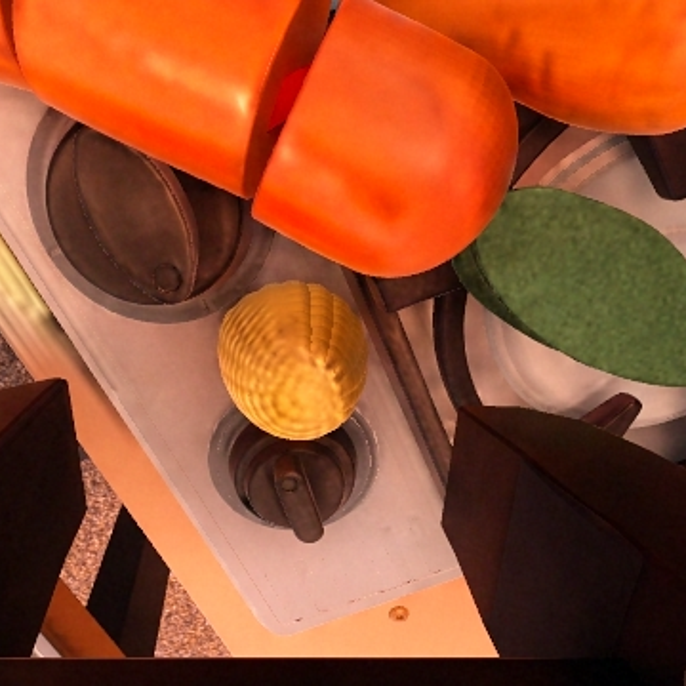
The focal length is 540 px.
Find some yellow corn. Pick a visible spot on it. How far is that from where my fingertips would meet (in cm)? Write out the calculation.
Where the fingertips would meet: at (271, 446), depth ≈ 7.8 cm
Yellow corn: at (298, 374), depth ≈ 10.6 cm
Forward = object depth − fingertip depth = 10.6 − 7.8 = 2.8 cm
Right of the fingertips ≈ 0.6 cm
Down from the fingertips ≈ -0.9 cm
Straight-line distance = √(forward² + right² + down²) = √(2.8² + 0.6² + (-0.9)²) = 3.0 cm
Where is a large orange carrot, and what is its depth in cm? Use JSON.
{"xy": [385, 141], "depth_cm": 7.3}
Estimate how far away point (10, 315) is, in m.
0.15
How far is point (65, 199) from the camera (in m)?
0.12
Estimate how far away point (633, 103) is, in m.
0.08
